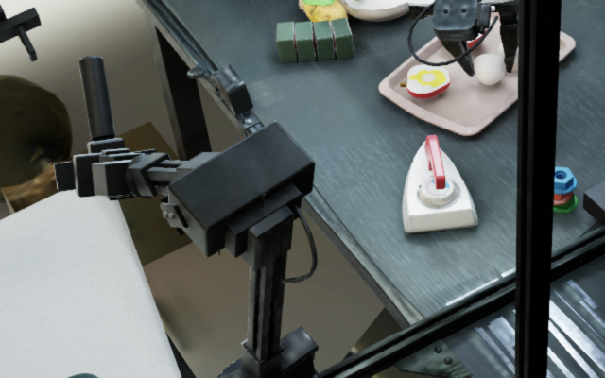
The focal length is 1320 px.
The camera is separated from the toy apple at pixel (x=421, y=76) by 1.57 m.
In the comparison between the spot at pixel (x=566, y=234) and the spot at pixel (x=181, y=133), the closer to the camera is the spot at pixel (x=566, y=234).
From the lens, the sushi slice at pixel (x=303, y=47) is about 1.63 m away.
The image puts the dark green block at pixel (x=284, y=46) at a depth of 1.63 m.
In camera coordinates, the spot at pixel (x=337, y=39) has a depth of 1.62 m.
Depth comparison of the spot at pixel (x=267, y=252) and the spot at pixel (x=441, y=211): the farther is the spot at pixel (x=441, y=211).
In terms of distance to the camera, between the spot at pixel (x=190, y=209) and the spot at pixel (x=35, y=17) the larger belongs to the spot at pixel (x=35, y=17).
